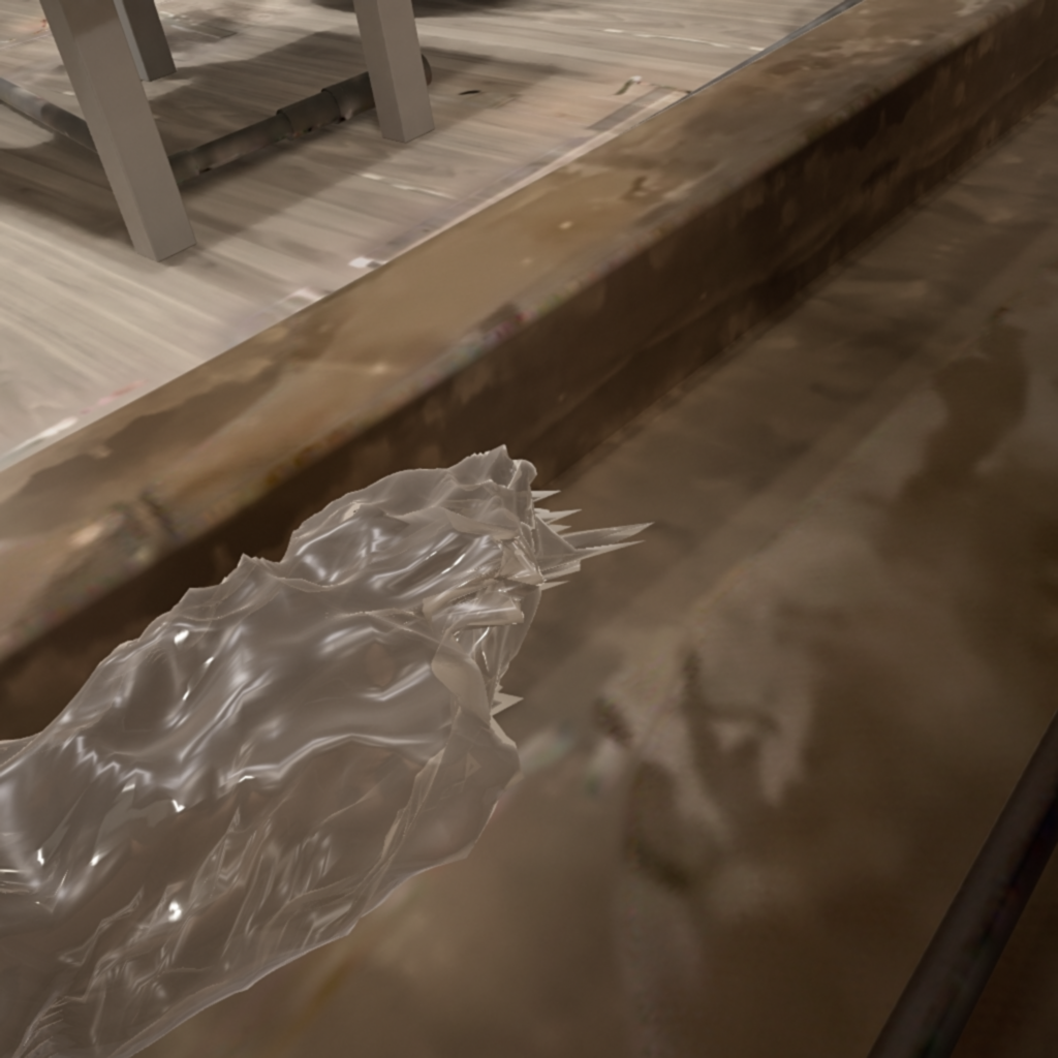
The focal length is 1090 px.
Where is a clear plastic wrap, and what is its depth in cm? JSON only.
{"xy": [126, 911], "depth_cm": 24.2}
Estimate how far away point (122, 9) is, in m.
1.28
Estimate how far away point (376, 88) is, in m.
1.03
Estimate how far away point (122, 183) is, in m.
0.87
